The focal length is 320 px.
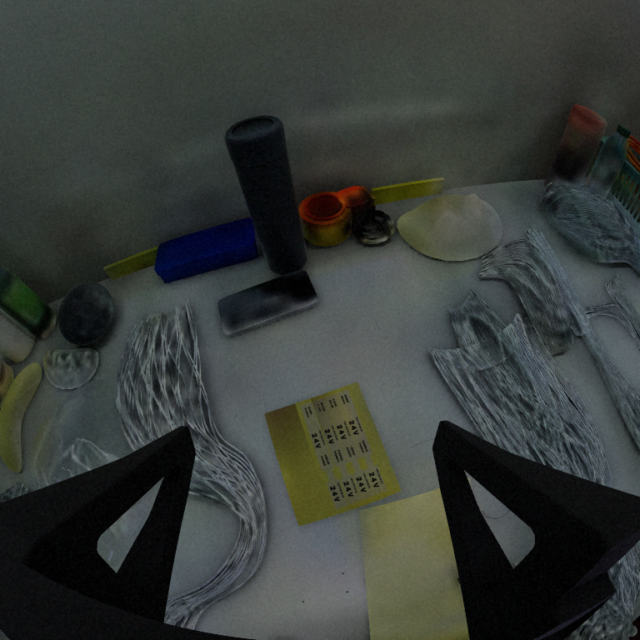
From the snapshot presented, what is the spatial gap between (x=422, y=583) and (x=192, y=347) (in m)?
0.432

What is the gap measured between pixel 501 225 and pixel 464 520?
1.829 feet

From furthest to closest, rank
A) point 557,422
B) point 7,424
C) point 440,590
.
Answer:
point 7,424 → point 557,422 → point 440,590

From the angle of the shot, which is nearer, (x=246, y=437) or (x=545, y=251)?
(x=246, y=437)

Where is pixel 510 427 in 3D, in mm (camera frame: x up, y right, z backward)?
(-128, 228, -324)

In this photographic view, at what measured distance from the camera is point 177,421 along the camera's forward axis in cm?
33.8

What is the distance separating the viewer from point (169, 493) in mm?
87

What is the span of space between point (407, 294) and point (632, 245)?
0.540m

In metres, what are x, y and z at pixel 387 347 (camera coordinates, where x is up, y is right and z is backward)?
(-0.035, 0.089, -0.414)

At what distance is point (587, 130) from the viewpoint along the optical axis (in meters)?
0.383

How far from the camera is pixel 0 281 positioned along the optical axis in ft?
1.181

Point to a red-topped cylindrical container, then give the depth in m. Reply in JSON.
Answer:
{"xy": [582, 140], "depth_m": 0.407}

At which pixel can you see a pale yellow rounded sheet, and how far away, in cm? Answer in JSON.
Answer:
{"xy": [461, 217], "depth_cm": 45.8}

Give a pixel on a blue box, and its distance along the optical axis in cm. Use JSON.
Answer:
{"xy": [228, 252], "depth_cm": 48.5}

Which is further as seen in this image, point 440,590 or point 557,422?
point 557,422

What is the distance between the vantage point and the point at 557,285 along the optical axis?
1.350 feet

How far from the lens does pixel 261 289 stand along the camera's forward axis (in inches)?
18.47

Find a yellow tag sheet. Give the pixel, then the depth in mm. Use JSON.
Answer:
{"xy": [321, 460], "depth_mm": 347}

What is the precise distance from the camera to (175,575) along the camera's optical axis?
11.04 inches

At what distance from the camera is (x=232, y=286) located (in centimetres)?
49.2

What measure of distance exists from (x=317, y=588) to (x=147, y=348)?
0.372 meters

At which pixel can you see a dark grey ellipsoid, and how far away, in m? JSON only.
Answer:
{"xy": [84, 305], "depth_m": 0.413}
